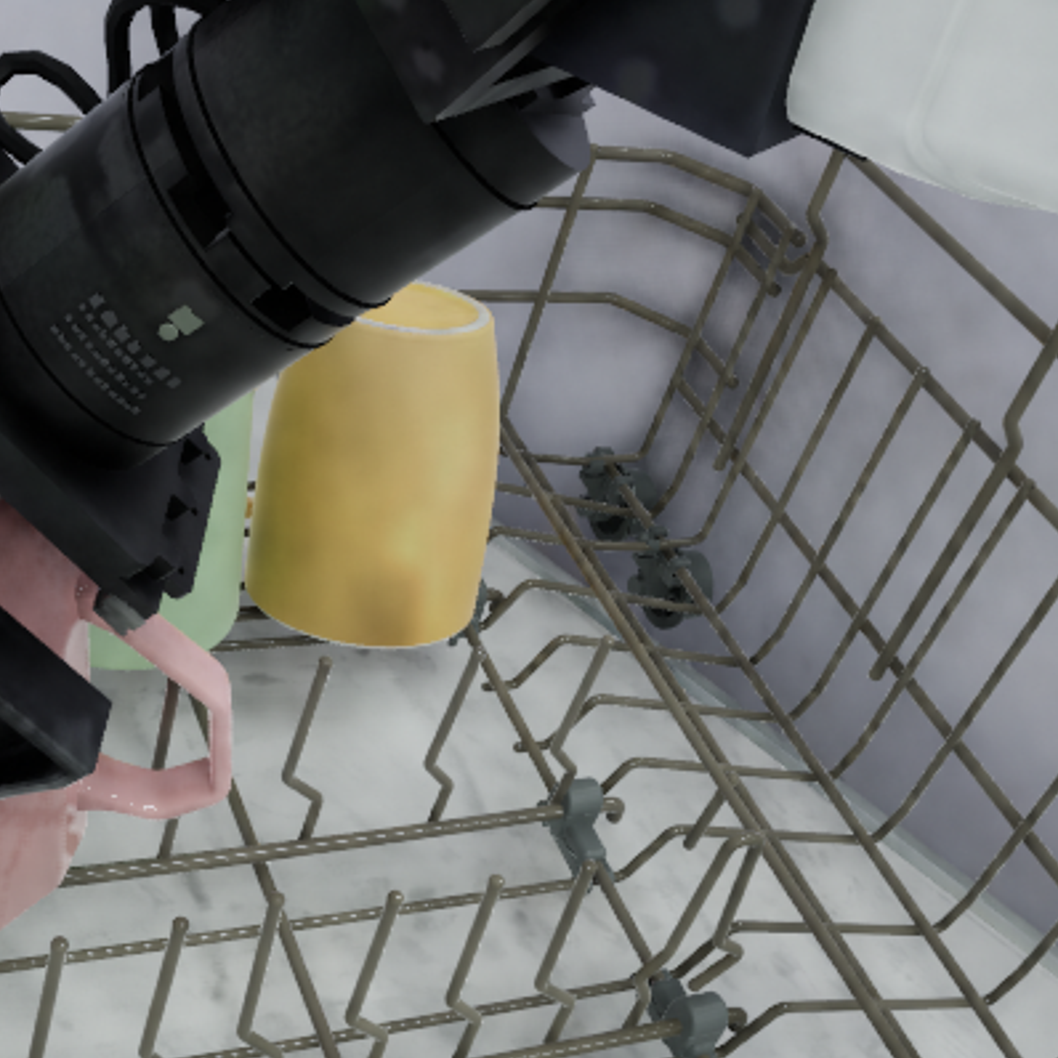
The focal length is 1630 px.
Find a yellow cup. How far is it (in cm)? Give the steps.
Position in the image: (330, 543)
Opposite edges: (263, 443), (494, 481)
Apparent span = sqrt((494 - 263)**2 + (481 - 443)**2) = 234 px
Actual span ~ 7.6 cm
Distance from the camera = focal length * actual span / apparent span = 1630 * 7.6 / 234 = 52.9 cm
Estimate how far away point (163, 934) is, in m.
0.50
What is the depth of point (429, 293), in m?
0.53
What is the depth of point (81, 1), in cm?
62.5
